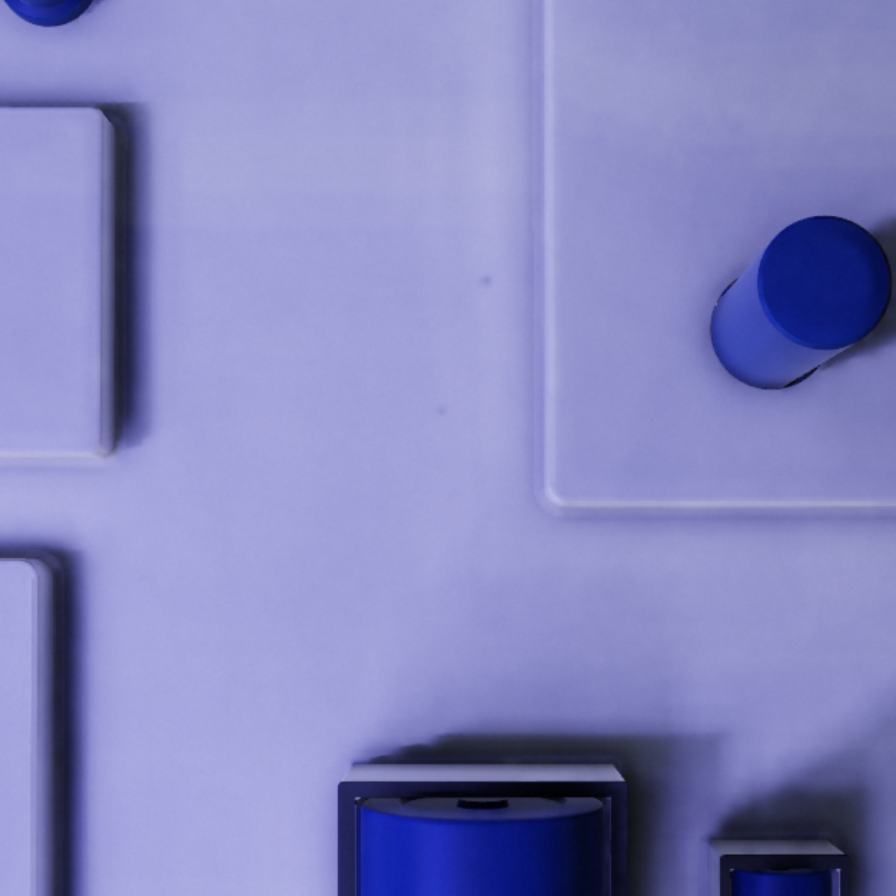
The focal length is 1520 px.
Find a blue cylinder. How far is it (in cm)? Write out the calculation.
Location: (759, 317)
Endpoints: (755, 258), (845, 348)
Apparent size = sqrt((845 - 755)^2 + (348 - 258)^2) = 127 px
Actual size: about 1.5 cm
Distance = focal length * actual size / apparent size = 1520 * 1.5 / 127 = 18.0 cm
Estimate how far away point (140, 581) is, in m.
0.226
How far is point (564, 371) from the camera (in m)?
0.213
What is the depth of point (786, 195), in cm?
21.4
